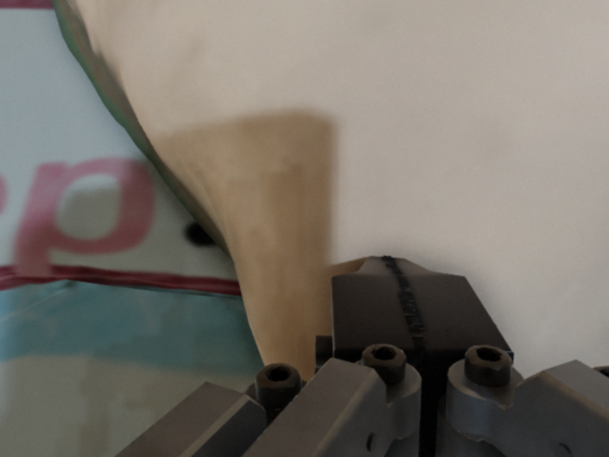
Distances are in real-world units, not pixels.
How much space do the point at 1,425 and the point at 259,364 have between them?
0.076 metres

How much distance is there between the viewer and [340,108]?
124 millimetres

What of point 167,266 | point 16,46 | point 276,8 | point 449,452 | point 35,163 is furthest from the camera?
point 16,46

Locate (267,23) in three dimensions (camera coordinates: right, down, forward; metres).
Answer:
(-0.010, -0.056, 0.142)

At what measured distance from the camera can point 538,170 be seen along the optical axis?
104 millimetres

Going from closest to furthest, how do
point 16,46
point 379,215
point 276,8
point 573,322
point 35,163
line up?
point 573,322 < point 379,215 < point 276,8 < point 35,163 < point 16,46

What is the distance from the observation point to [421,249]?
116mm

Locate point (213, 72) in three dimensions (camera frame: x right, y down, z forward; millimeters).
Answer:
(-26, -45, 149)

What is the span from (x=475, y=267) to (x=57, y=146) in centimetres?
18.1

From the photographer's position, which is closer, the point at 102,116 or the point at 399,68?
the point at 399,68

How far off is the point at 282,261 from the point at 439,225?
3.8cm

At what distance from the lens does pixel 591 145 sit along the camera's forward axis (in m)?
0.099

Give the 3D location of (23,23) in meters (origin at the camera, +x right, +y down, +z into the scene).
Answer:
(-0.147, -0.107, 0.271)

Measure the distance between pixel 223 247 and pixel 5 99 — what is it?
13.9cm

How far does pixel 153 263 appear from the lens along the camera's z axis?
18.2 centimetres

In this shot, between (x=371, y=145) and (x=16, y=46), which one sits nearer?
(x=371, y=145)

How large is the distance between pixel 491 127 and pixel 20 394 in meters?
0.151

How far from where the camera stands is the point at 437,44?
118 millimetres

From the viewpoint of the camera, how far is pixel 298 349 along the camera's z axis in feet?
0.419

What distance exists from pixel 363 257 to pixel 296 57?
5.4 centimetres

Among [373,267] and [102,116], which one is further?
[102,116]

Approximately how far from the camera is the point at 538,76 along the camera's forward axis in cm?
10.8

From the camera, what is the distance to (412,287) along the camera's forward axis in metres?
0.093
